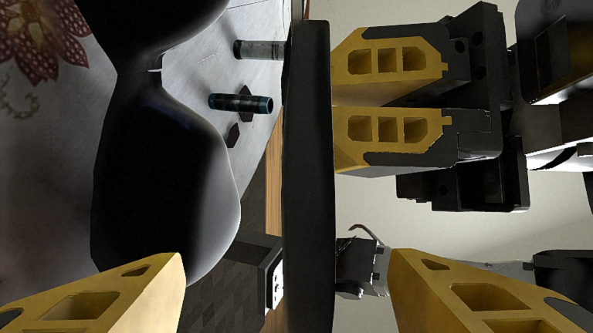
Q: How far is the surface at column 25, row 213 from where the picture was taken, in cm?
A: 16.7cm
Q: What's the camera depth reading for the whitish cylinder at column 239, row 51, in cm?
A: 32.7cm
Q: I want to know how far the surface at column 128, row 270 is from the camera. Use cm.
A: 8.0cm
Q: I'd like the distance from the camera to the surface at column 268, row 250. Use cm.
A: 56.3cm
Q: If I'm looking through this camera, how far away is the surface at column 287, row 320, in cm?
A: 7.9cm
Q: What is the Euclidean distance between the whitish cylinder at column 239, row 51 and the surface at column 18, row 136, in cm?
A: 20.9cm
